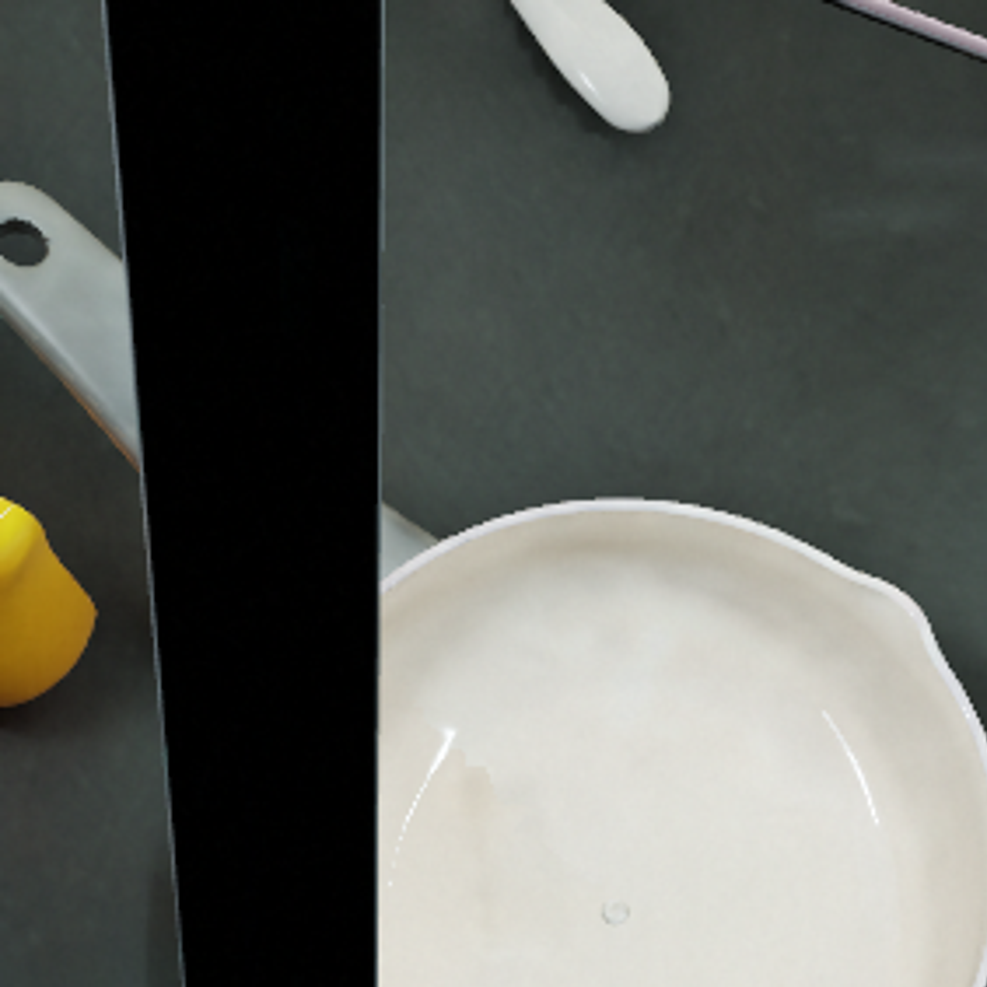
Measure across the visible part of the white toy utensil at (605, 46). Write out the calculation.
Real span ≈ 1.3 cm
Opposite edges: (567, 78), (629, 28)
Span in pixels = sqrt((629 - 567)^2 + (78 - 28)^2) = 80 px
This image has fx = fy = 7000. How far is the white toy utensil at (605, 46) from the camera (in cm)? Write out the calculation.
Distance = focal length * real span / span in pixels = 7000 * 1.3 / 80 = 113.8 cm
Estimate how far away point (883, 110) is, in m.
1.150
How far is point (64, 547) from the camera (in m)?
1.111
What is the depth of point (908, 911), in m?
1.094
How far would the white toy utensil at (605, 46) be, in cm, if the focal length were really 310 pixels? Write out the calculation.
Distance = focal length * real span / span in pixels = 310 * 1.3 / 80 = 5.0 cm
